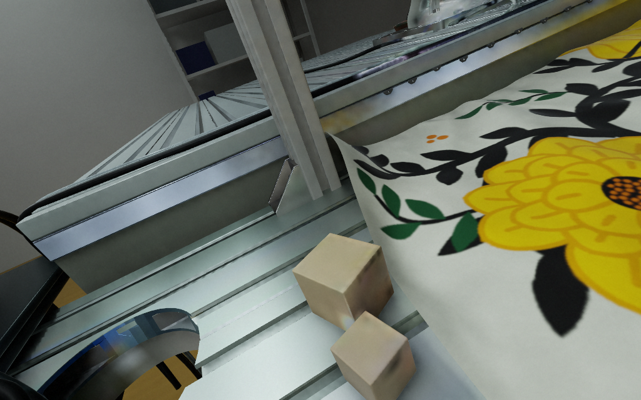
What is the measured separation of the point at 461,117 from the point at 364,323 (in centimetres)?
26.2

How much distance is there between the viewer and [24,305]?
208mm

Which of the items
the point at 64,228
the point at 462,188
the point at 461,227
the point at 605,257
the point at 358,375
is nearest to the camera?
the point at 358,375

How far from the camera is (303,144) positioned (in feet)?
0.751

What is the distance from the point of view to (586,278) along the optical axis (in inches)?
4.20

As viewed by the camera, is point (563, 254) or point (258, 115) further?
point (258, 115)

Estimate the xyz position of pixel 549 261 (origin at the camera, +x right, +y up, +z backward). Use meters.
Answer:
(0.095, -0.026, -0.118)

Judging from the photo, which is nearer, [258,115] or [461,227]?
[461,227]

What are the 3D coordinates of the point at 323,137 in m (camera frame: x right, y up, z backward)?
(0.003, 0.052, -0.233)

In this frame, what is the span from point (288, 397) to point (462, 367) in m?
0.067

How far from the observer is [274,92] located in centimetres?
20.8

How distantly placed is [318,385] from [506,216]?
0.125m

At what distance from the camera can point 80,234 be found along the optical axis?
22.3 centimetres

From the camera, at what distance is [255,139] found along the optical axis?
25.0 cm

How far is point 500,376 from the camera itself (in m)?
0.095

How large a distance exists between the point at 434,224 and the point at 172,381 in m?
0.532

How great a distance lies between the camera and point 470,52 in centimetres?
30.7
